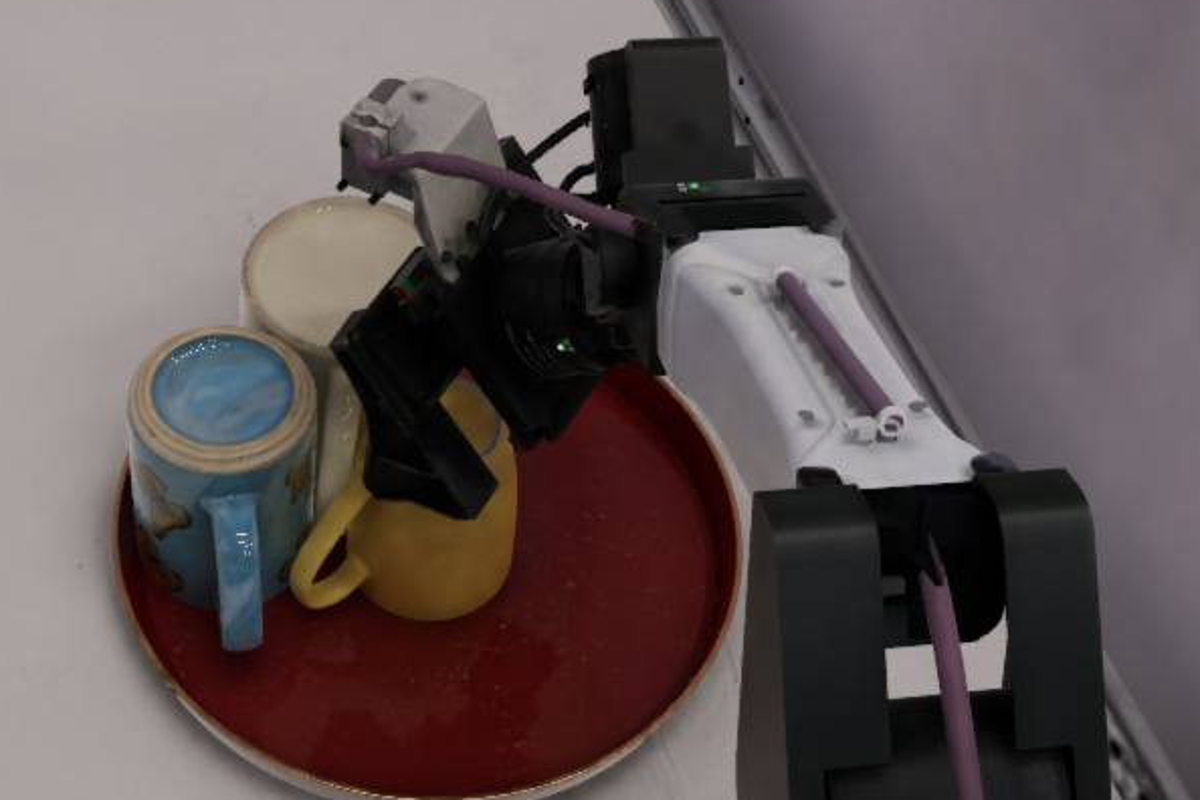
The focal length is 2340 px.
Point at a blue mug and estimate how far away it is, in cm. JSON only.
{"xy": [235, 403], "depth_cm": 105.4}
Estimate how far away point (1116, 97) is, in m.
1.086
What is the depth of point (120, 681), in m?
1.091
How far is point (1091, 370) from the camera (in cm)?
115.9
